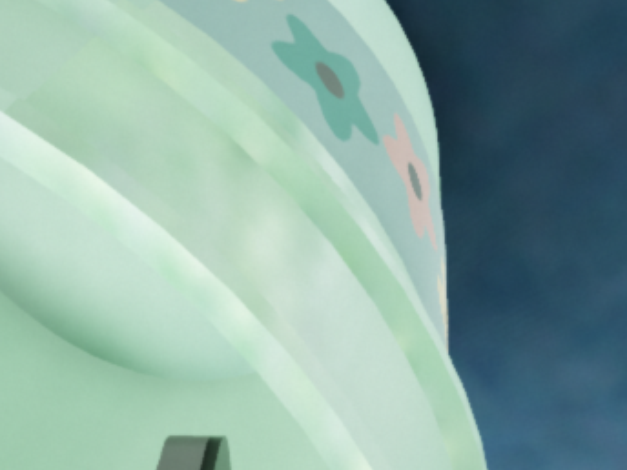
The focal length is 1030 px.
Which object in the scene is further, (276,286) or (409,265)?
(409,265)

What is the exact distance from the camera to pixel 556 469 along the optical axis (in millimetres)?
238

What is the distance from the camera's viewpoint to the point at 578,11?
0.591 ft

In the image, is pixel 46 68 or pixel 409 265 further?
pixel 409 265

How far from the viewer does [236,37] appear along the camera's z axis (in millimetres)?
116

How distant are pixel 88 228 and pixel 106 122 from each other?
14.3 cm

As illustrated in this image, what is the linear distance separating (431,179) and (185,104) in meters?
0.073

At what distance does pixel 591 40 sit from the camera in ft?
0.599

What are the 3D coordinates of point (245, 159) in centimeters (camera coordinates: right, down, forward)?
(-0.6, -0.7, 9.5)

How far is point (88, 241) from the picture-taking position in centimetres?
22.6

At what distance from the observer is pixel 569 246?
20.6 cm

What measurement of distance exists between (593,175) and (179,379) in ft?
0.347

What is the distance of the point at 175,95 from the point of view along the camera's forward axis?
93mm

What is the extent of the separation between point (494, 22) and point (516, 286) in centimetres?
5.8

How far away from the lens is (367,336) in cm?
9.8

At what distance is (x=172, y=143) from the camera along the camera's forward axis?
89 millimetres

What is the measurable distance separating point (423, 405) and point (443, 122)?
100mm

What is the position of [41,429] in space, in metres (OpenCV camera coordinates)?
(-0.057, 0.040, 0.225)

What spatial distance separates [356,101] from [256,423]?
105 millimetres

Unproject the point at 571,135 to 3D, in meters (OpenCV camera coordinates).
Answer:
(0.049, -0.019, 0.193)
